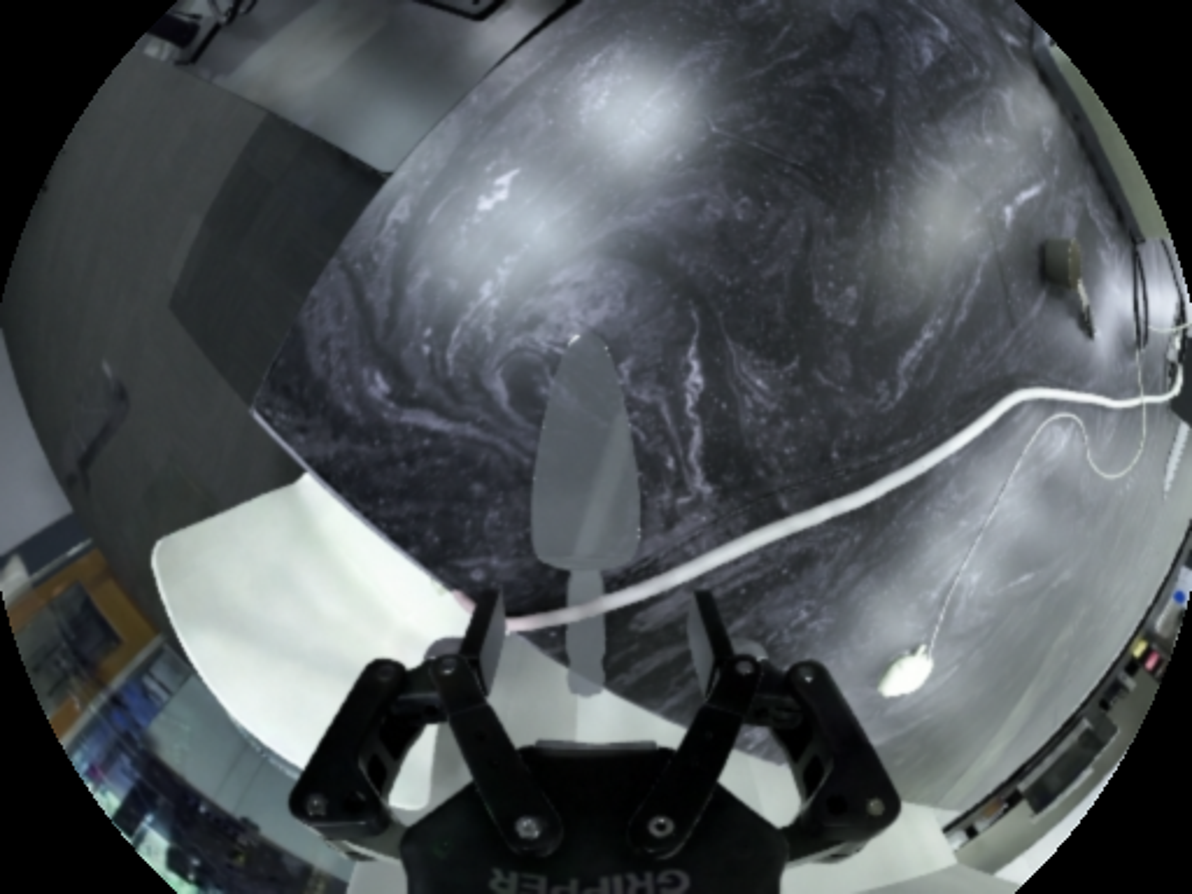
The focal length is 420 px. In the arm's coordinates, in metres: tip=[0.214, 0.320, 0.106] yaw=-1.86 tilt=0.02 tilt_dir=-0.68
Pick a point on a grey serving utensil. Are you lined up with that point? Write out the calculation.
Grey serving utensil: at (578, 494)
Going straight down, the gripper lands at: (594, 527)
Gap right in the picture ≈ -0.008 m
Gap up in the picture ≈ 0.017 m
Picture right, in the arm's axes = (cos(yaw), sin(yaw)) = (cos(-1.86), sin(-1.86)) = (-0.285, -0.958)
Picture up, in the arm's axes = (-sin(yaw), cos(yaw)) = (0.958, -0.285)
Move = gap right × picture right + gap up × picture up = -0.008 × (-0.285, -0.958) + 0.017 × (0.958, -0.285) = (0.019, 0.003) m
New position = tip + move = (0.214, 0.320) + (0.019, 0.003) = (0.233, 0.323) m
Distance to move = √(0.019² + 0.003²) = 0.019 m
Lined up (within 0.02 m)? 0.019 < 0.02, so yes
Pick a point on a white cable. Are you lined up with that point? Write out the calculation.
White cable: at (741, 543)
Going straight down, the gripper lands at: (594, 527)
Gap right in the picture ≈ 0.071 m
Gap up in the picture ≈ 0.001 m
Picture right, in the arm's axes = (cos(yaw), sin(yaw)) = (cos(-1.86), sin(-1.86)) = (-0.285, -0.958)
Picture up, in the arm's axes = (-sin(yaw), cos(yaw)) = (0.958, -0.285)
Move = gap right × picture right + gap up × picture up = 0.071 × (-0.285, -0.958) + 0.001 × (0.958, -0.285) = (-0.019, -0.068) m
New position = tip + move = (0.214, 0.320) + (-0.019, -0.068) = (0.195, 0.252) m
Distance to move = √((-0.019)² + (-0.068)²) = 0.071 m
Lined up (within 0.02 m)? 0.071 ≥ 0.02, so no
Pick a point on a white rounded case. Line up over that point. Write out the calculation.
White rounded case: at (906, 673)
Going straight down, the gripper lands at: (594, 527)
Gap right in the picture ≈ 0.264 m
Gap up in the picture ≈ -0.156 m
Picture right, in the arm's axes = (cos(yaw), sin(yaw)) = (cos(-1.86), sin(-1.86)) = (-0.285, -0.958)
Picture up, in the arm's axes = (-sin(yaw), cos(yaw)) = (0.958, -0.285)
Move = gap right × picture right + gap up × picture up = 0.264 × (-0.285, -0.958) + (-0.156) × (0.958, -0.285) = (-0.225, -0.208) m
New position = tip + move = (0.214, 0.320) + (-0.225, -0.208) = (-0.011, 0.112) m
Distance to move = √((-0.225)² + (-0.208)²) = 0.306 m
Lined up to begin with (within 0.02 m)? 0.306 ≥ 0.02, so no
